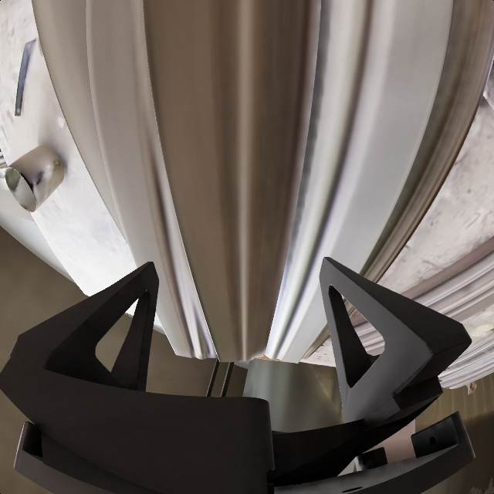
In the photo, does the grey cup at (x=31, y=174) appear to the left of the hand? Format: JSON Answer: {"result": true}
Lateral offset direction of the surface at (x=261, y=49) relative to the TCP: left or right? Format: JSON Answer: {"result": "right"}
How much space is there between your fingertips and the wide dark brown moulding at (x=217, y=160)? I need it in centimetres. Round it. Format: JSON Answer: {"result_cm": 6}
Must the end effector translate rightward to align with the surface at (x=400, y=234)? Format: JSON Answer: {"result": true}
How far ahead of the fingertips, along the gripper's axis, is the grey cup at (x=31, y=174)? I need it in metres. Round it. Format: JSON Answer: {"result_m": 0.10}
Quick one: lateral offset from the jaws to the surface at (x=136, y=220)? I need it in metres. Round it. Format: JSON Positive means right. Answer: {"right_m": -0.07}
